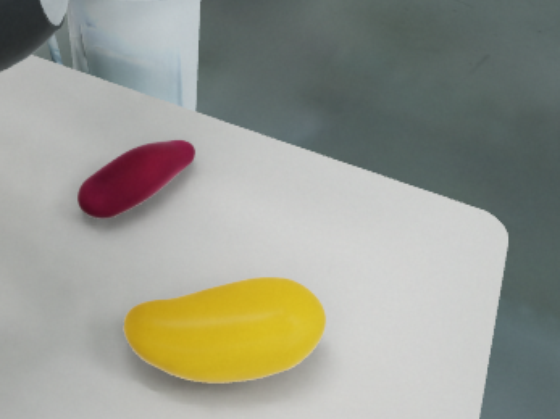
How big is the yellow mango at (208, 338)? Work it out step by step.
True span ≈ 12.3 cm
Edge pixels: (138, 354), (324, 312)
Span in the image = √((324 - 138)² + (354 - 312)²) = 191 px
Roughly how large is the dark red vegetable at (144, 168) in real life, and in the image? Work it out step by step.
True span ≈ 10.9 cm
Edge pixels: (83, 210), (187, 141)
Span in the image = √((187 - 83)² + (210 - 141)²) = 125 px
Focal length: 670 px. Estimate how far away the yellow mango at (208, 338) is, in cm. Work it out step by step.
Distance from the camera = focal length · true span / span in the image = 670 · 12.3 / 191 = 43.1 cm
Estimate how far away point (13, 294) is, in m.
0.48
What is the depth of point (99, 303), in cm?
48.6
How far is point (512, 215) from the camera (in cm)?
170.7
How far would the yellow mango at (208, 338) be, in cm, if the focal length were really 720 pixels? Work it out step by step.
Distance from the camera = focal length · true span / span in the image = 720 · 12.3 / 191 = 46.4 cm
